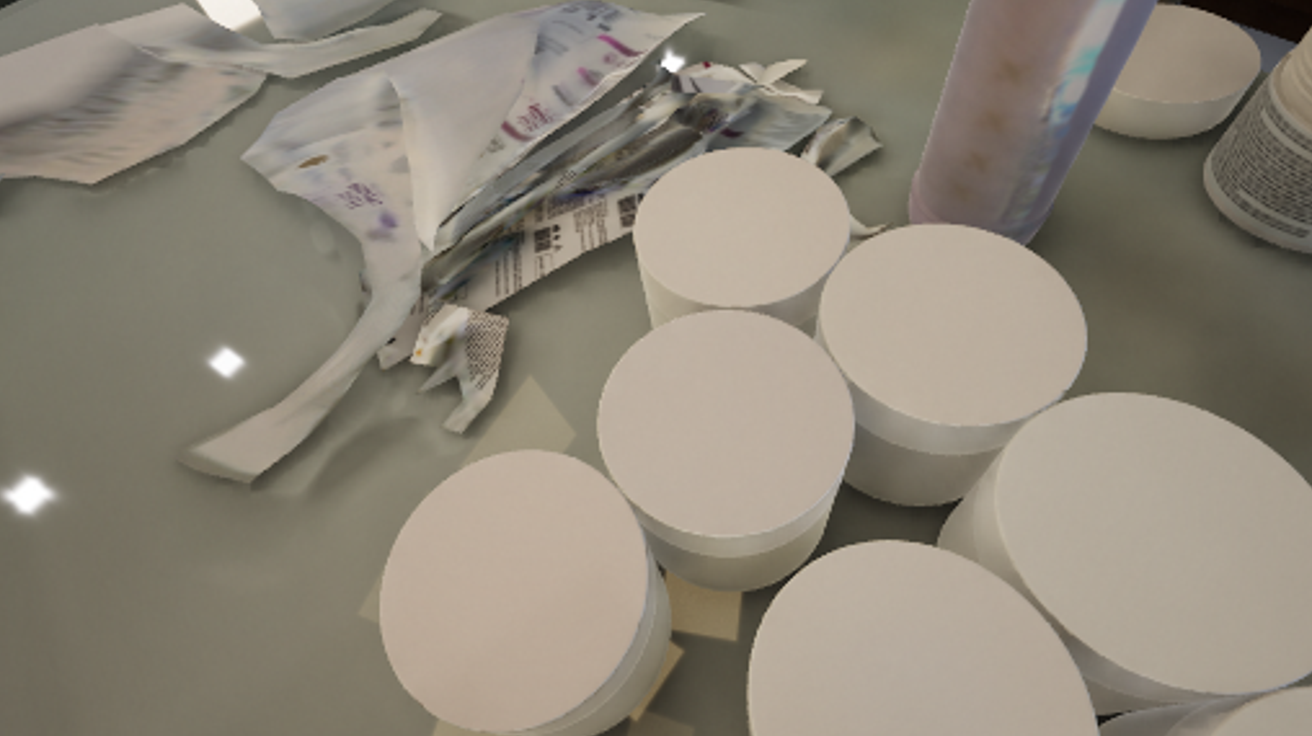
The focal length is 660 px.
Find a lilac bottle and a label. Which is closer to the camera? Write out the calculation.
Lilac bottle: pixel (1080, 21), depth ≈ 26.2 cm
Label: pixel (189, 37), depth ≈ 64.9 cm
Depths: 26.2 < 64.9
Closer: lilac bottle
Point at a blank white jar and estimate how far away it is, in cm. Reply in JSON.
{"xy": [773, 564], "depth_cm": 27.9}
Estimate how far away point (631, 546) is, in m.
0.240
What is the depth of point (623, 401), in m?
0.271
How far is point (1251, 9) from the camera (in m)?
1.470
